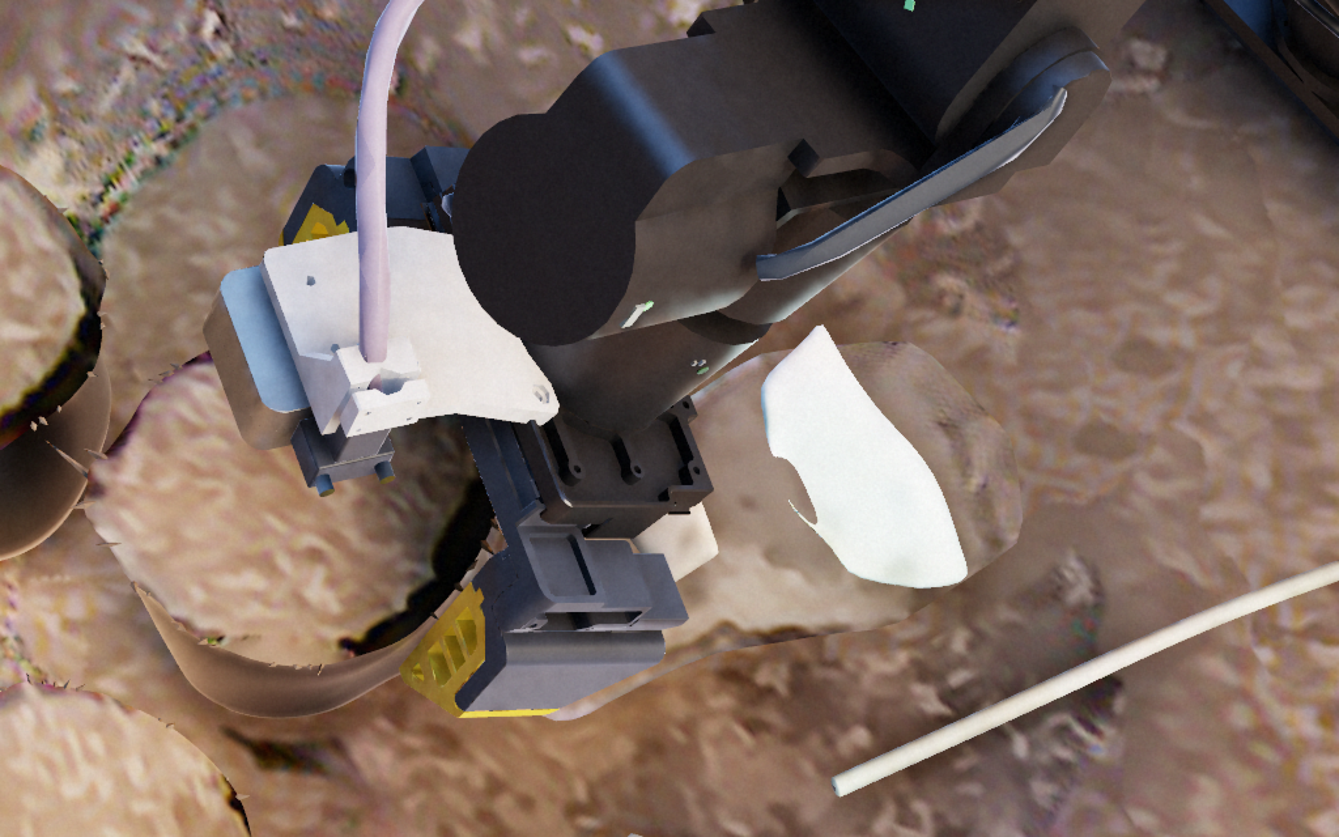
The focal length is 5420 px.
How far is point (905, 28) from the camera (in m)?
1.31
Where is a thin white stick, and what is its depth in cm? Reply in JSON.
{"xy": [1109, 666], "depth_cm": 154.1}
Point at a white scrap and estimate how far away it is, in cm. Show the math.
Pixel: (879, 489)
Edges: (772, 370), (934, 587)
Size in pixels = √((934 - 772)² + (587 - 370)²) = 271 px
True size ≈ 8.0 cm
Distance = focal length · true size / size in pixels = 5420 · 8.0 / 271 = 160.0 cm
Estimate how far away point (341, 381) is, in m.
1.34
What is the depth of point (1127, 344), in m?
1.58
